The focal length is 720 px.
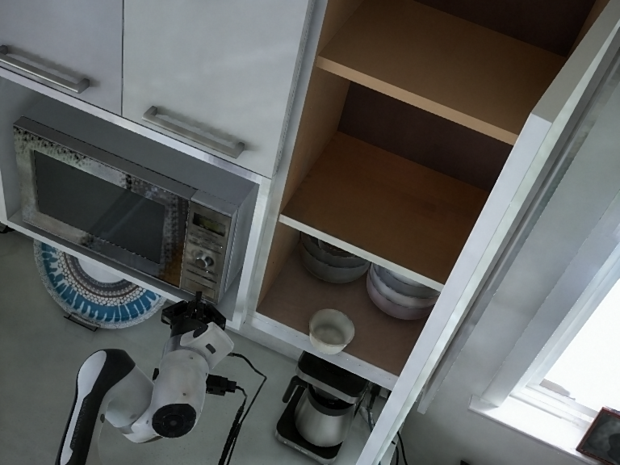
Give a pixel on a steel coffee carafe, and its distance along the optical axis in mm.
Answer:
(324, 421), 1777 mm

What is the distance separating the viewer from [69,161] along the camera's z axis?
4.514 ft

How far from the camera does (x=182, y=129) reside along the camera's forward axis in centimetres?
116.8

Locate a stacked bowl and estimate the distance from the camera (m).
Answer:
(395, 283), 1.448 m

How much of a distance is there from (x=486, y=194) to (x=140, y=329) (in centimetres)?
108.7

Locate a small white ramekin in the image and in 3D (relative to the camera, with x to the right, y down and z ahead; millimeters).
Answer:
(332, 339), at (45, 217, 1452)

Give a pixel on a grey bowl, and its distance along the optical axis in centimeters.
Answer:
(324, 269), 152.2 centimeters

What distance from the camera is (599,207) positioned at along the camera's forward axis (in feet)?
4.69

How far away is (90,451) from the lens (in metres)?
1.08

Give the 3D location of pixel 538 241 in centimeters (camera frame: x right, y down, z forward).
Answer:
(48.9, 2.0, 153.5)

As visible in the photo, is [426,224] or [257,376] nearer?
[426,224]

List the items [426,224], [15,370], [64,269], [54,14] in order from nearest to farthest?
[54,14]
[426,224]
[15,370]
[64,269]

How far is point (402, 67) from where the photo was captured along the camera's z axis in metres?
1.09

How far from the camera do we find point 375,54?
3.623ft

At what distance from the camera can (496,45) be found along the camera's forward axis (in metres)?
1.21

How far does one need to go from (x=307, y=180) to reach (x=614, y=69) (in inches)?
24.84

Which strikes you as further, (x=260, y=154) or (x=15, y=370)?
(x=15, y=370)

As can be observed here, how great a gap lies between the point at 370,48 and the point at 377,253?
359 mm

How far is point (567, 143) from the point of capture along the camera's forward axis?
980 mm

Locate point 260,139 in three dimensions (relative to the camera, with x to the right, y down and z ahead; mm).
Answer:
(-80, -151, 1156)

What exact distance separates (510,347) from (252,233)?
0.80 m
